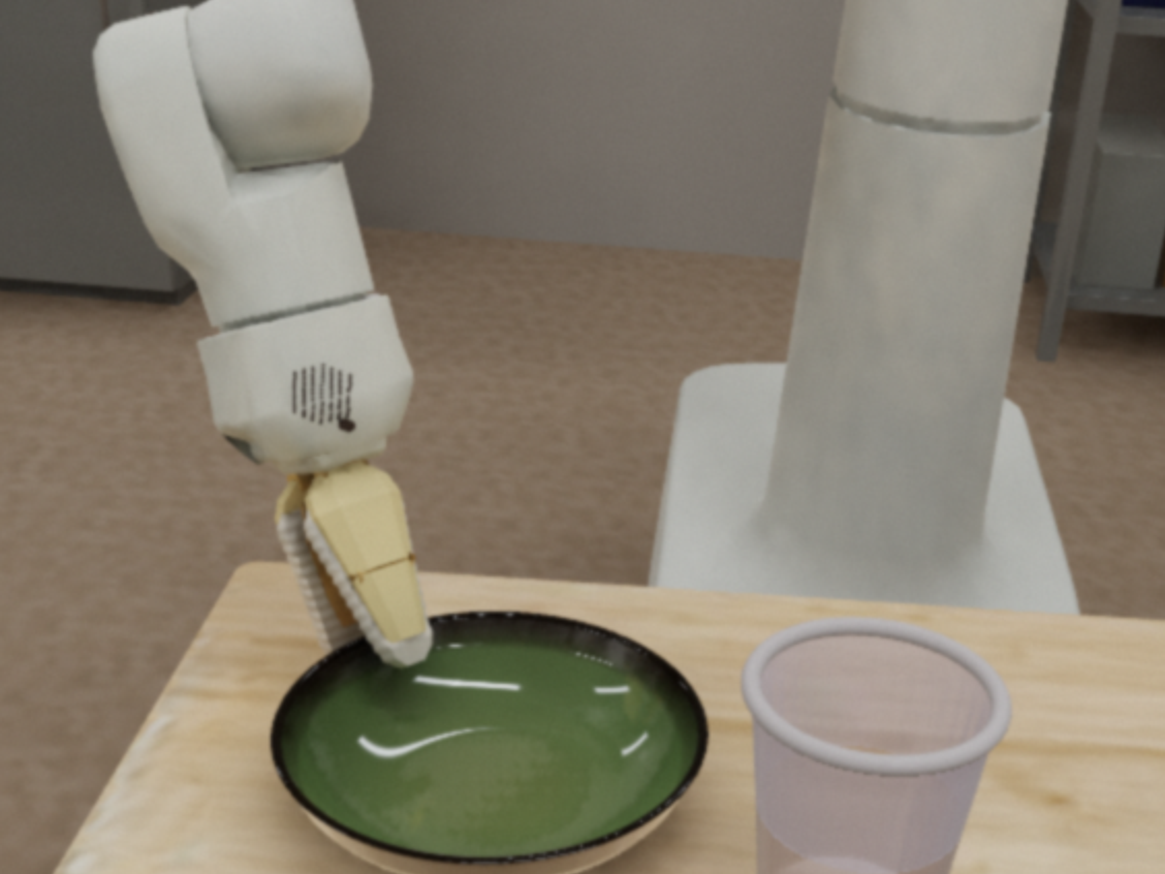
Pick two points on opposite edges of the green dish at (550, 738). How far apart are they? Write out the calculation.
True size ≈ 19.5 cm
Edge pixels: (271, 750), (705, 750)
Size in the image = 705 - 271 = 434 px
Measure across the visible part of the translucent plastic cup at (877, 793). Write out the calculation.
True size ≈ 8.8 cm
Edge pixels: (756, 802), (978, 787)
Size in the image = √((978 - 756)² + (802 - 787)²) = 223 px
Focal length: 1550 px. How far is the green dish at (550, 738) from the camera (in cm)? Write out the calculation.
Depth = focal length · true size / size in the image = 1550 · 19.5 / 434 = 69.6 cm
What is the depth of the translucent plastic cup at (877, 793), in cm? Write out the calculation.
Depth = focal length · true size / size in the image = 1550 · 8.8 / 223 = 61.2 cm
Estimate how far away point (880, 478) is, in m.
1.16
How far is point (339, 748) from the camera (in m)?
0.73
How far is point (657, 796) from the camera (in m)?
0.71
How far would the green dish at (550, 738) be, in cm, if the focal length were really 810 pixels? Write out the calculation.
Depth = focal length · true size / size in the image = 810 · 19.5 / 434 = 36.4 cm
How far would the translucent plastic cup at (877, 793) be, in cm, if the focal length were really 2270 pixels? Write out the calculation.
Depth = focal length · true size / size in the image = 2270 · 8.8 / 223 = 89.6 cm
